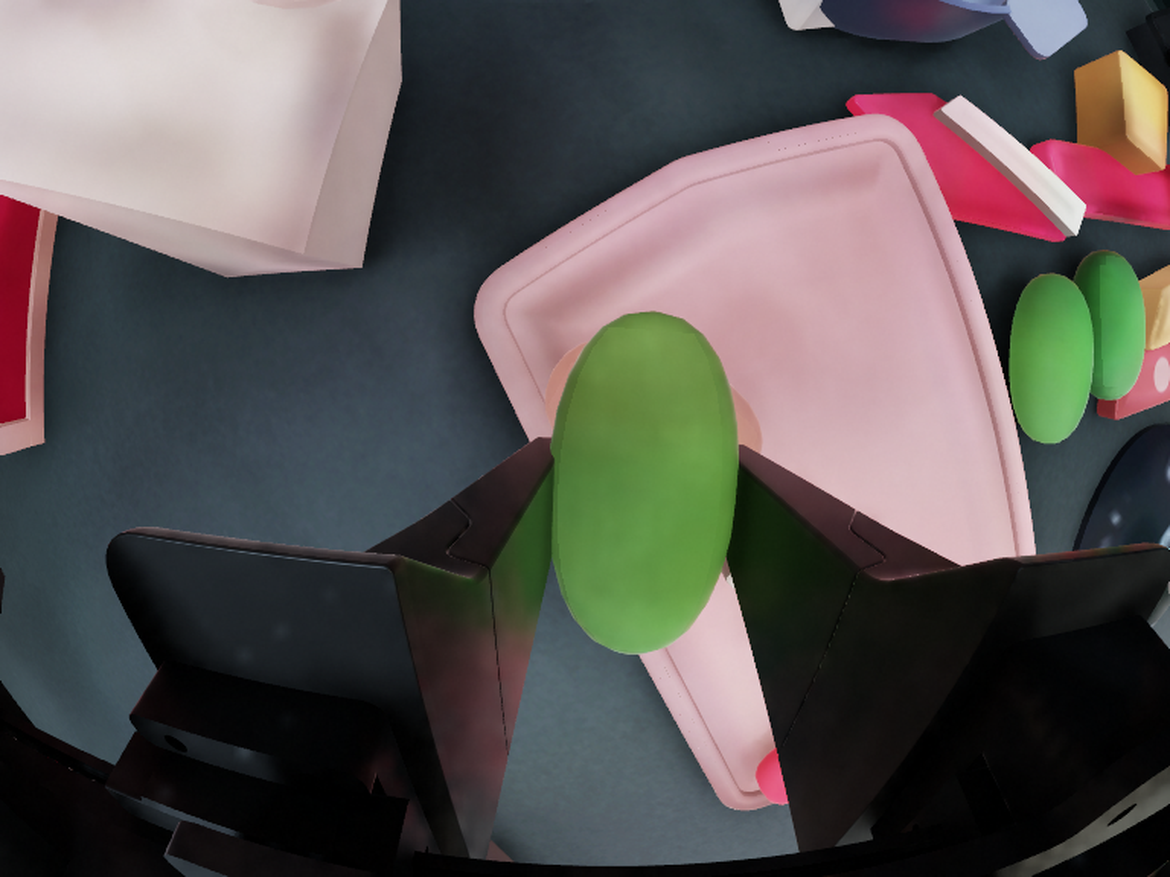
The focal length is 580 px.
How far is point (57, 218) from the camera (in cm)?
15.6
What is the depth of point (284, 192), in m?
0.087
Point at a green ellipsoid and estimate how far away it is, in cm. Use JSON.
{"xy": [649, 527], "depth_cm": 8.8}
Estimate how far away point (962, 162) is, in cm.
15.0
